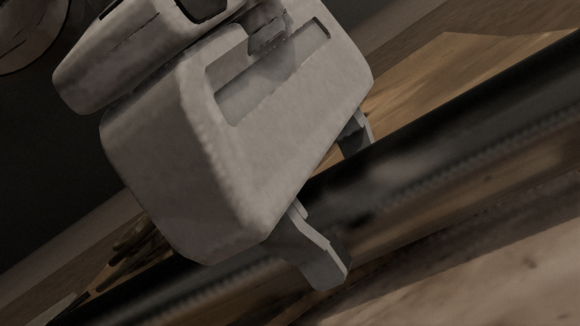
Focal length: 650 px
1. For this image, determine the depth of the coiled cable at 143,239.
A: 29 inches
B: 62 inches
C: 134 inches
A
2. Calculate the distance from the coiled cable at 143,239 to pixel 325,117.
A: 18 inches
B: 26 inches
C: 13 inches
A
3. what depth is pixel 68,43 at
A: 15 inches
B: 23 inches
C: 10 inches
A
